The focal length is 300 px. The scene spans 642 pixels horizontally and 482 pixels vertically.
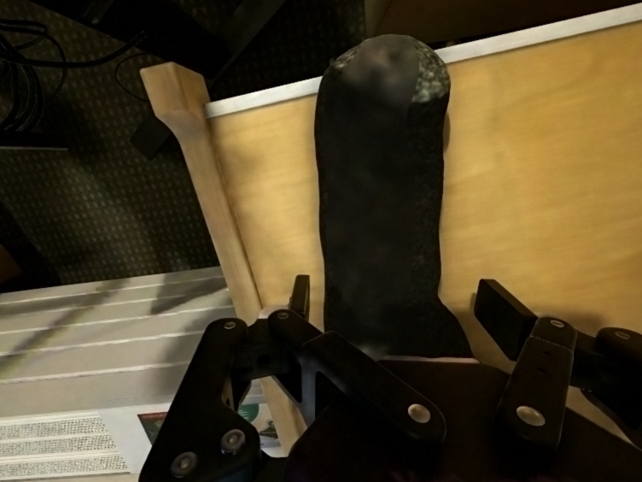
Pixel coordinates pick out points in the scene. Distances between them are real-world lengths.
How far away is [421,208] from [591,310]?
0.505 feet

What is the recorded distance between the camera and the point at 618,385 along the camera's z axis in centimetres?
10.1

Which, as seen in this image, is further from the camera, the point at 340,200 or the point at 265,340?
the point at 340,200

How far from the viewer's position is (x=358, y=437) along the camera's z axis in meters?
0.068

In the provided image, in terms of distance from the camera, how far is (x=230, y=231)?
0.197m

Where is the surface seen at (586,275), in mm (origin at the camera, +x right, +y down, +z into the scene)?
(180, 23, 202)

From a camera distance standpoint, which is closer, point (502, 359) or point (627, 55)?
point (627, 55)

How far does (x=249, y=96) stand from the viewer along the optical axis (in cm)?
17.1

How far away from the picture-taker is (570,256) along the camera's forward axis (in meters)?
0.198

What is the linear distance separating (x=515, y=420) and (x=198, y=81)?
0.681ft

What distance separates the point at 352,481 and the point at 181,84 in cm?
17.9

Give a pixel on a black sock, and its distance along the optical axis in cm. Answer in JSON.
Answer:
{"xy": [382, 255], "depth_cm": 17.5}

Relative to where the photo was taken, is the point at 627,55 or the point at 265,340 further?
the point at 627,55

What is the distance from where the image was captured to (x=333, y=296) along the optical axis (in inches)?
7.67

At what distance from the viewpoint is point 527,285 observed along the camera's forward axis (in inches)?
8.11

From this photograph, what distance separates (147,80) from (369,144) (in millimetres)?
119

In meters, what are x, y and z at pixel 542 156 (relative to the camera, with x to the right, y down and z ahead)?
(0.132, -0.050, 0.178)

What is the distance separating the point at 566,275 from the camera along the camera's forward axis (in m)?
0.202
